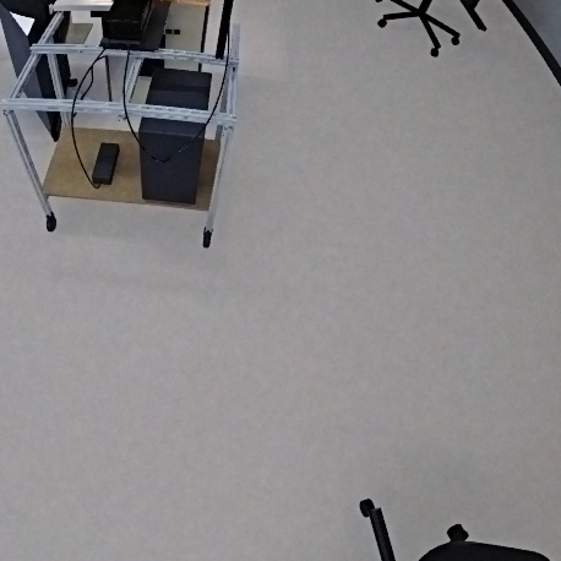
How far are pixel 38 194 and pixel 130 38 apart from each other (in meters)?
0.53

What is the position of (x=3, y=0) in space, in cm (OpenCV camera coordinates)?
(-88.2, -92.2, 93.2)

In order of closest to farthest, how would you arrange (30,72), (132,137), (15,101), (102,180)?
(15,101) → (30,72) → (102,180) → (132,137)

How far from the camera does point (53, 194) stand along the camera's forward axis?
109.4cm

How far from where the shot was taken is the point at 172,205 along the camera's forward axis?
117.9cm

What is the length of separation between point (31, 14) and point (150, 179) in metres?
0.68

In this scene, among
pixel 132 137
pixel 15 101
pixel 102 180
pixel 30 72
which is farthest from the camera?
pixel 132 137

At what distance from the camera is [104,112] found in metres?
0.79

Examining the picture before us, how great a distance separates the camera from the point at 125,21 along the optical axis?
79.4 cm

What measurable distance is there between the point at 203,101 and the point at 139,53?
207 mm

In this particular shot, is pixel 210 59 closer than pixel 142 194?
Yes

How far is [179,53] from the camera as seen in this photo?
89.0 centimetres

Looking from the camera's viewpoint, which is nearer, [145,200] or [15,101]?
[15,101]

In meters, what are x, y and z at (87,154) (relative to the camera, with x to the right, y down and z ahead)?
(-0.600, -0.394, 1.173)

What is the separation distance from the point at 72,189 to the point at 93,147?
0.559 feet

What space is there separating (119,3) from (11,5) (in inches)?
19.52

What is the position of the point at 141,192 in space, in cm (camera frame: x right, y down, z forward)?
(-40.8, -25.9, 116.9)

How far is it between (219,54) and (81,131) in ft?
1.94

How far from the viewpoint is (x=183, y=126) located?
0.93m

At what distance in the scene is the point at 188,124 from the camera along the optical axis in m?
0.93

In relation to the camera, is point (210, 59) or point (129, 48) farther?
point (210, 59)

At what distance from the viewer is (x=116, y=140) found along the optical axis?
4.002 feet

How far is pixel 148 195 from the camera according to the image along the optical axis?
1.14 meters
